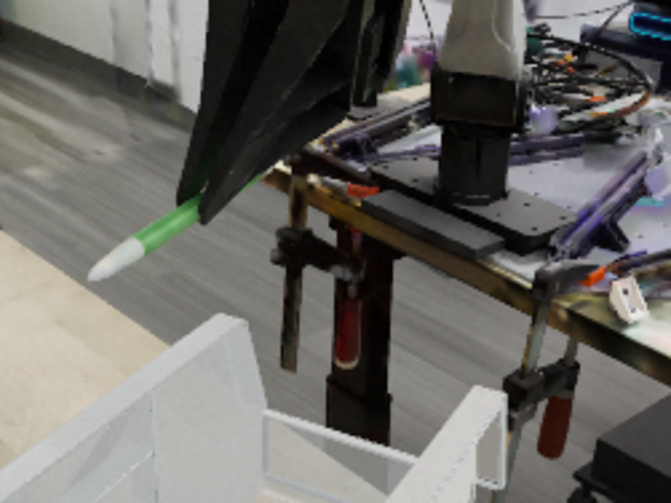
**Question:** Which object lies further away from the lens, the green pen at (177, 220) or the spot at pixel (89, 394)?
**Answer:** The spot at pixel (89, 394)

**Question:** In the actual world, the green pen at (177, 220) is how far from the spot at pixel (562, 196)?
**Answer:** ~27.8 inches

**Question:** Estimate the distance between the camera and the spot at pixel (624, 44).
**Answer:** ~54.9 inches

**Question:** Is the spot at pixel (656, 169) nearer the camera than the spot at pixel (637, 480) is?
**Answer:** Yes

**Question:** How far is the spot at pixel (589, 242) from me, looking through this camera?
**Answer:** ~36.7 inches

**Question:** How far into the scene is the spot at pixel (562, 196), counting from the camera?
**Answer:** ~41.0 inches

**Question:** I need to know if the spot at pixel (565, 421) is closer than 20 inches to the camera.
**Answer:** No

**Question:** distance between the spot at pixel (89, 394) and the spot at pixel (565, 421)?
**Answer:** ~17.8 inches

